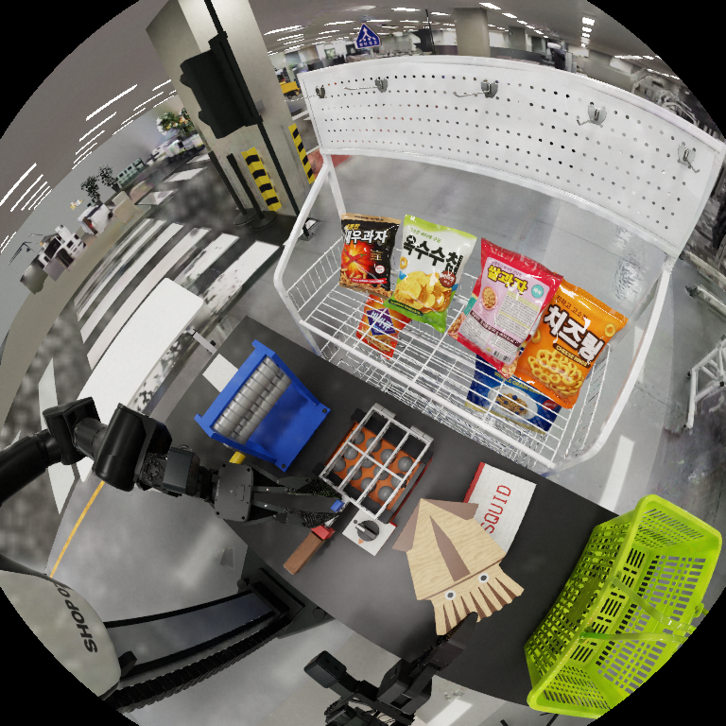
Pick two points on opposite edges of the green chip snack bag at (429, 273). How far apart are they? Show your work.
Actual span ~ 13.4 cm
Endpoints: (399, 263), (458, 284)
Span in the image = sqrt((458 - 399)**2 + (284 - 263)**2) = 63 px
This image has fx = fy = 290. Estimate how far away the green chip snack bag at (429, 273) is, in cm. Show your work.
Depth = focal length * actual span / span in the image = 290 * 13.4 / 63 = 61.7 cm
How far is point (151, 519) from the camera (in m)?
1.44
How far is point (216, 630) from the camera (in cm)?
51.9
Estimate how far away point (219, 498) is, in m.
0.33
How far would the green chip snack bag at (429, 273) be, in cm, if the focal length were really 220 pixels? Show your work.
Depth = focal length * actual span / span in the image = 220 * 13.4 / 63 = 46.8 cm
